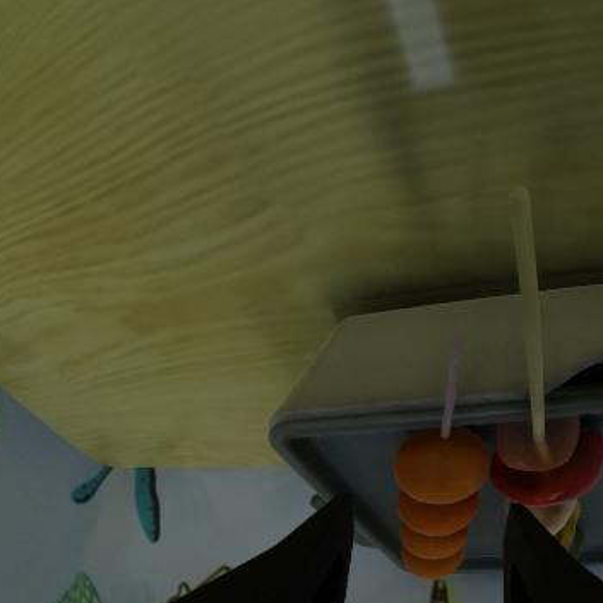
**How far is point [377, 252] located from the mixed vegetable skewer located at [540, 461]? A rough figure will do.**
~4 inches

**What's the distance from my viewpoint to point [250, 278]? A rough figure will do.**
It's roughly 9 inches from the lens.

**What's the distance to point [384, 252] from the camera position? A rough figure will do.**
Around 8 inches.

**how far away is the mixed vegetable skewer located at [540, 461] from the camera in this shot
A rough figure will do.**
The camera is 5 inches from the mixed vegetable skewer located at [540, 461].

